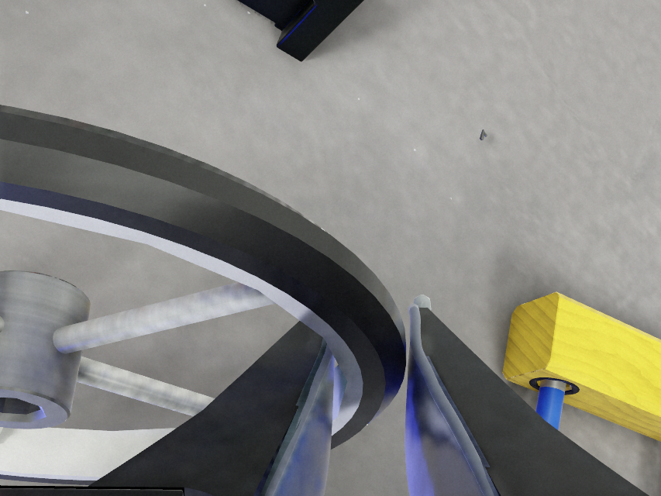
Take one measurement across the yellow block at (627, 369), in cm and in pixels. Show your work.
Real span: about 3.3 cm
Edge pixels: (608, 419), (643, 331)
Span in the image = sqrt((643 - 608)^2 + (419 - 331)^2) = 95 px
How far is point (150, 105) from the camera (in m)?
0.269
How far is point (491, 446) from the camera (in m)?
0.092
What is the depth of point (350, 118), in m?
0.303
